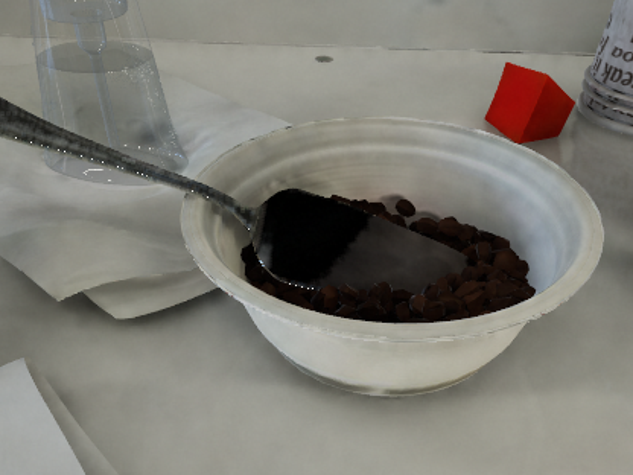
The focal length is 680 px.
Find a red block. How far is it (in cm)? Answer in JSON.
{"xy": [527, 93], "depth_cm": 42.4}
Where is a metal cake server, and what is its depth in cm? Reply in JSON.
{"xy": [326, 241], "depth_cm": 27.3}
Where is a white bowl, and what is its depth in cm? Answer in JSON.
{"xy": [445, 186], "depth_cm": 31.4}
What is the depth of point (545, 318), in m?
0.292
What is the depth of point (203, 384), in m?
0.256
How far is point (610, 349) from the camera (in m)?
0.278
